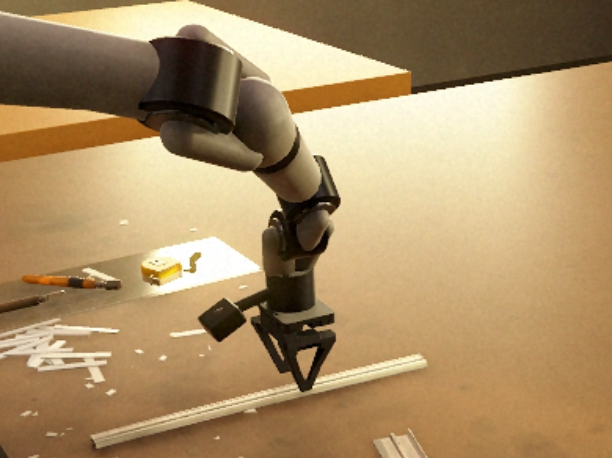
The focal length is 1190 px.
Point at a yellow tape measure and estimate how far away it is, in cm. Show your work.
Pixel: (167, 270)
Edge pixels: (141, 272), (182, 272)
Size in pixels = 182 - 141 = 41 px
Real size ~ 5.9 cm
Distance = focal length * real size / size in pixels = 1190 * 5.9 / 41 = 171.2 cm
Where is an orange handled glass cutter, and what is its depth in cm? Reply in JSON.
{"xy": [58, 281], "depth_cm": 174.4}
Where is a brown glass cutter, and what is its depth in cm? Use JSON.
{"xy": [32, 301], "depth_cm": 167.8}
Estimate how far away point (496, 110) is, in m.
2.700
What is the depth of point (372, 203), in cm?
210.5
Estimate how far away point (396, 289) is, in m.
1.740
